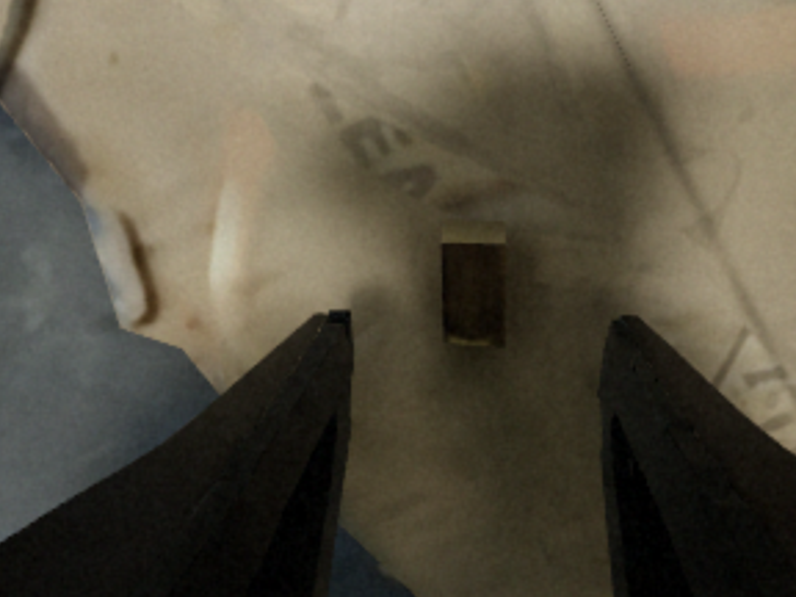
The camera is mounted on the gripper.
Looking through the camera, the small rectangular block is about 4.5 in away.
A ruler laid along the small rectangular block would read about 0.8 in.
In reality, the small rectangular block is 0.4 in wide.
